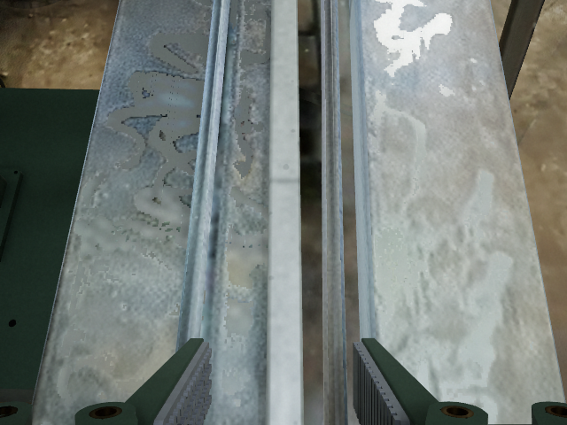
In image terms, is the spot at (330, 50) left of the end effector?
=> nope
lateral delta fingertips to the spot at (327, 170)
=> right 20 millimeters
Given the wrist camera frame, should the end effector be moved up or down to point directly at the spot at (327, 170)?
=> up
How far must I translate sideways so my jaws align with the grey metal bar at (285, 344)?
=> right 1 millimeter
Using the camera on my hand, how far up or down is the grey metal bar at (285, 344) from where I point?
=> up 7 millimeters
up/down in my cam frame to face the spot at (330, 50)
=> up
